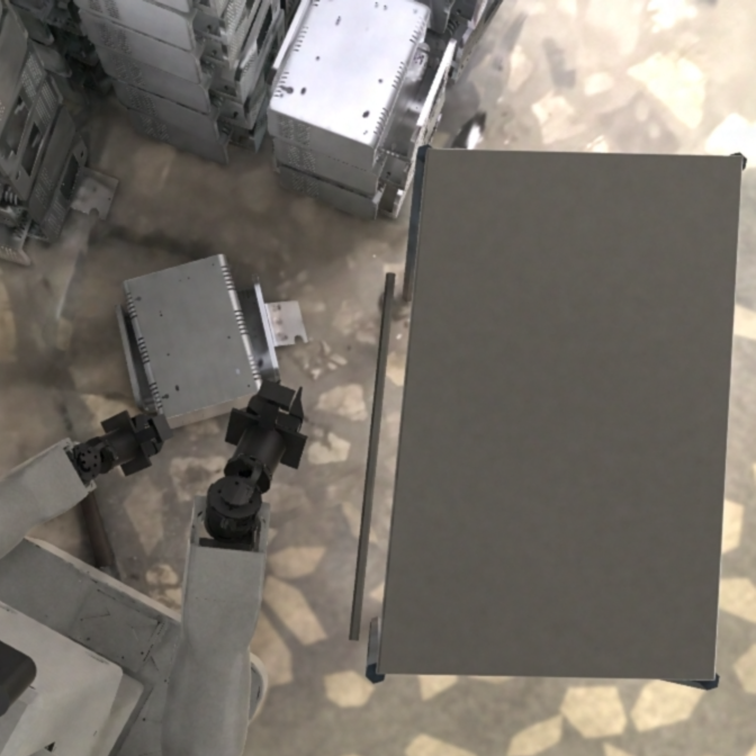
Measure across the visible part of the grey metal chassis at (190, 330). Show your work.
Physical size ≈ 26.7 cm
Edges: (172, 267), (215, 416)
Size in pixels = √((215 − 172)² + (416 − 267)²) = 155 px
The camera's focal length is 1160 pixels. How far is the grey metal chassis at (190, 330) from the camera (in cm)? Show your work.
Distance from the camera = focal length × physical size ÷ size in pixels = 1160 × 26.7 ÷ 155 = 199.8 cm
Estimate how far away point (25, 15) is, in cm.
186.2
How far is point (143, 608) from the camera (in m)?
1.795
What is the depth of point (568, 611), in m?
1.253
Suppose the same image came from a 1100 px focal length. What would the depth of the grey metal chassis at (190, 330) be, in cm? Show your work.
Distance from the camera = focal length × physical size ÷ size in pixels = 1100 × 26.7 ÷ 155 = 189.5 cm
